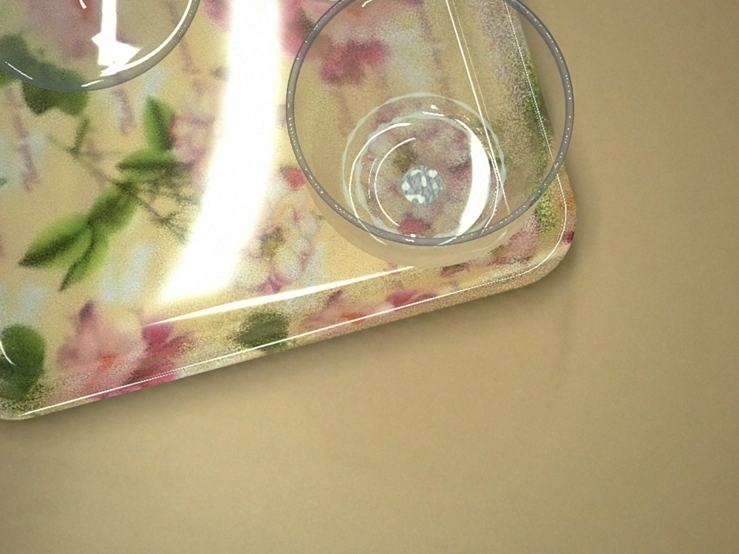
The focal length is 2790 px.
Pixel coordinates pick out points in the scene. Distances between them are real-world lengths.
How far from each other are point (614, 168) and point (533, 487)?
0.109 meters

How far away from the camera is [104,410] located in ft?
2.914

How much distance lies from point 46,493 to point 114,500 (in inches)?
0.86

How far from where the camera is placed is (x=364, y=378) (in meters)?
0.892

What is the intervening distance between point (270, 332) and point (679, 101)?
15.6cm

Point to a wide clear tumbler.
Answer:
(408, 135)

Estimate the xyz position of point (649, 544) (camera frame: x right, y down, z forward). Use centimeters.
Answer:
(8.8, 8.4, 88.0)

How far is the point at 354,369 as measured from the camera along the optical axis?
89.2cm

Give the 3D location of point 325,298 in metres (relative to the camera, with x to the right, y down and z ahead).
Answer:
(-0.014, 0.007, 0.894)

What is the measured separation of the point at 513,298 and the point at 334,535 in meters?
0.096

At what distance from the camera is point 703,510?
883 millimetres

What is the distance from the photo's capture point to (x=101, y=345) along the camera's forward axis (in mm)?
890

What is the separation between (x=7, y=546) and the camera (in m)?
0.877

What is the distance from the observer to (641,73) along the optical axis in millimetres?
918

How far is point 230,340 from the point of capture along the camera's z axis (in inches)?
34.68
